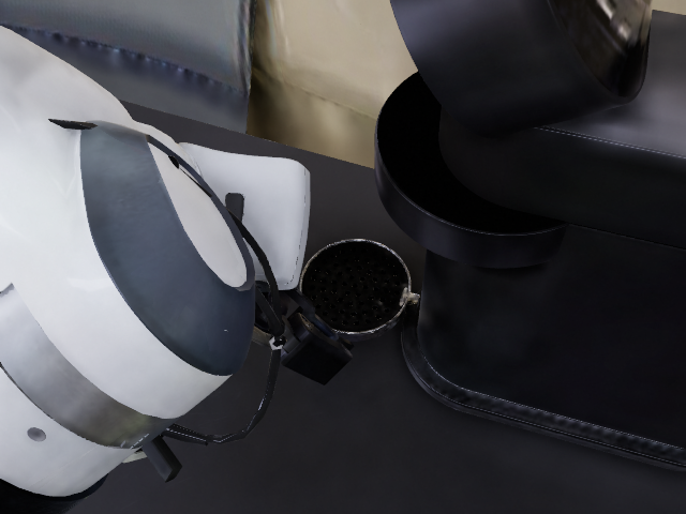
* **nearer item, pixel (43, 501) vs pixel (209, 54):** pixel (43, 501)
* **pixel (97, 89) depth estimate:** 31.6 centimeters
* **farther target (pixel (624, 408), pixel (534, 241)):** pixel (624, 408)
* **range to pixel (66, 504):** 27.9 centimeters
